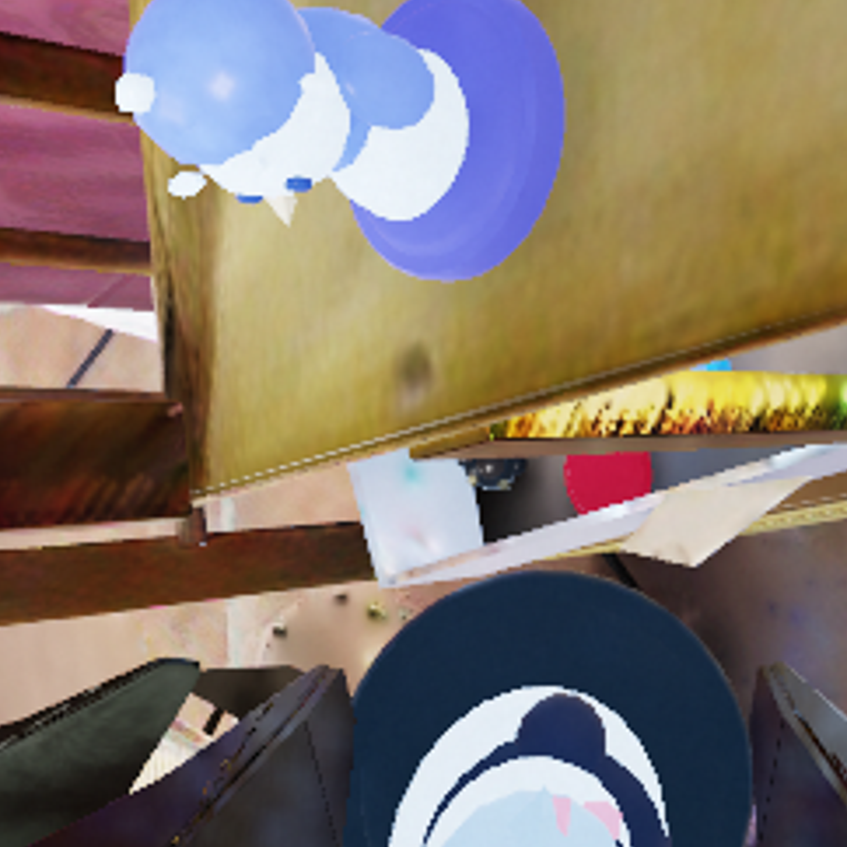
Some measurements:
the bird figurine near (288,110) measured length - 4.8 cm.
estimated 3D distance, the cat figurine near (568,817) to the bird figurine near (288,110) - 10.4 cm.
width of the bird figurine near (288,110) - 3.0 cm.
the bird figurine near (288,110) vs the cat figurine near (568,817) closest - The cat figurine.
